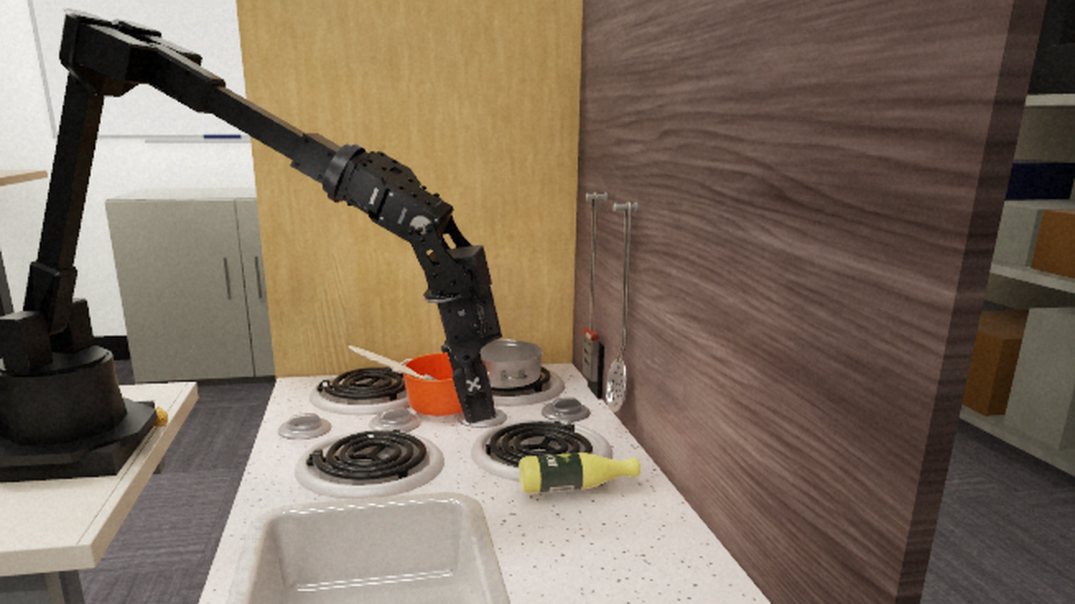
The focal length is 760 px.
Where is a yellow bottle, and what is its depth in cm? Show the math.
Pixel: (549, 479)
Endpoints: (518, 476), (640, 466)
Span in the image = sqrt((640 - 518)**2 + (476 - 466)**2) = 122 px
Actual span ~ 10.9 cm
Distance from the camera = focal length * actual span / span in the image = 760 * 10.9 / 122 = 67.9 cm
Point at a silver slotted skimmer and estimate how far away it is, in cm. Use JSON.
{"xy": [613, 394], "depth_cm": 82.5}
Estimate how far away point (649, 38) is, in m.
0.689
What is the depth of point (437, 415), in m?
0.838
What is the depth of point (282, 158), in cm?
88.9
